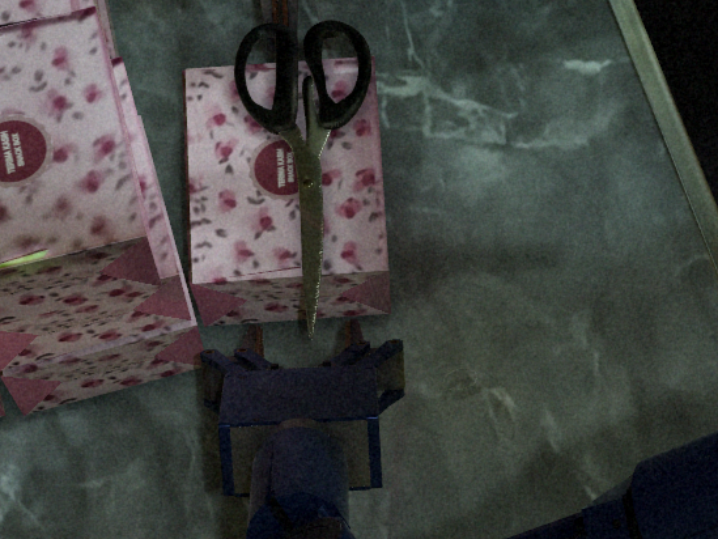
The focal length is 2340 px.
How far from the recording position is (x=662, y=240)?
143.9cm

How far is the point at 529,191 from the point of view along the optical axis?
1455 millimetres

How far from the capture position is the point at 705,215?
4.733ft

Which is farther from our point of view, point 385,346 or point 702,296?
point 702,296

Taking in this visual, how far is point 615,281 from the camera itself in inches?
56.26

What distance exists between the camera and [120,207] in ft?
4.009

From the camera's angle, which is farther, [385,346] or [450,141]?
[450,141]

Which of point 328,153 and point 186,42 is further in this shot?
point 186,42

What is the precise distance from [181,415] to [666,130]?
0.352 meters

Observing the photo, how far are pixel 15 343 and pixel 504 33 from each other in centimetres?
39.3

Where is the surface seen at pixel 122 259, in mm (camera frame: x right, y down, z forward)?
(-125, -5, 1238)

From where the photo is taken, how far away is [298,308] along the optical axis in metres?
1.408

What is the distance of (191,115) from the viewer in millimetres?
1403

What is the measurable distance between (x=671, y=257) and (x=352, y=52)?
0.244 m

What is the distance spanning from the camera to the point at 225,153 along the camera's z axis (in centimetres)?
139.2

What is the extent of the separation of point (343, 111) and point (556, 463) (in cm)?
24.4

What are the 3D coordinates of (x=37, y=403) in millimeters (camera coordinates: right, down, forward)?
(-191, 80, 1393)
